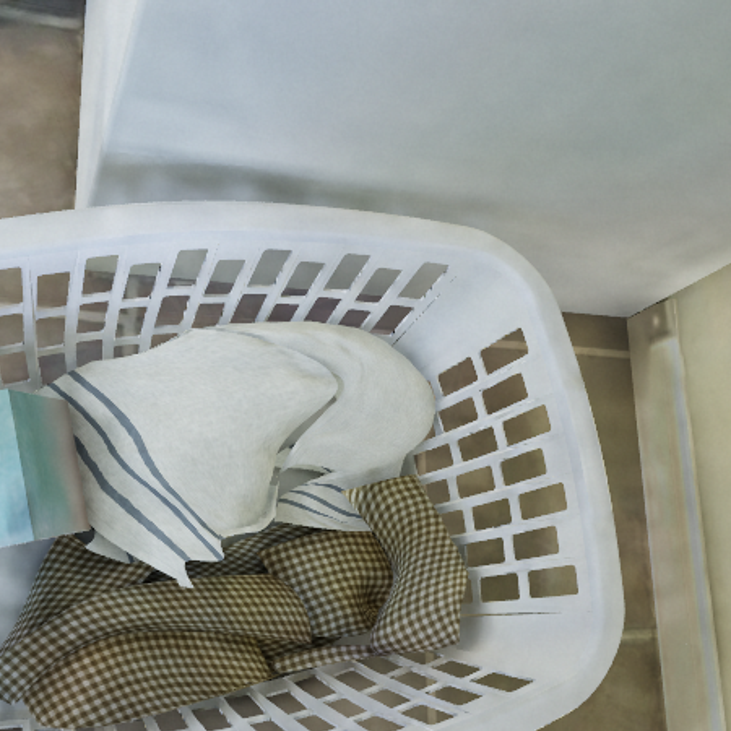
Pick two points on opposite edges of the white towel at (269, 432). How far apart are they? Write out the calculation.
Physical size ≈ 31.8 cm
Opposite edges: (83, 492), (427, 382)
Size in the image = √((427 − 83)² + (492 − 382)²) = 361 px
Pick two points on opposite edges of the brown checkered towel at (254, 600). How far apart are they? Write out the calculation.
Physical size ≈ 38.9 cm
Opposite edges: (1, 644), (464, 564)
Size in the image = √((464 − 1)² + (644 − 564)²) = 470 px
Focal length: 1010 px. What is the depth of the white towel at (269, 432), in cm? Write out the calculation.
Depth = focal length × physical size / size in the image = 1010 × 31.8 / 361 = 89.0 cm
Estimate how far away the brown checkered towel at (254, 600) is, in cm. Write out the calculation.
Depth = focal length × physical size / size in the image = 1010 × 38.9 / 470 = 83.6 cm
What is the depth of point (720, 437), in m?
1.017
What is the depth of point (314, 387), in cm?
87.6
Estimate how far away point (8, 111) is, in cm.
96.9
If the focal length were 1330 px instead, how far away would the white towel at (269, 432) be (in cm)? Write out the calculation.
Depth = focal length × physical size / size in the image = 1330 × 31.8 / 361 = 117.2 cm
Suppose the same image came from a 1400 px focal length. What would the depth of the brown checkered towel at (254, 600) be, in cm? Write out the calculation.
Depth = focal length × physical size / size in the image = 1400 × 38.9 / 470 = 115.9 cm
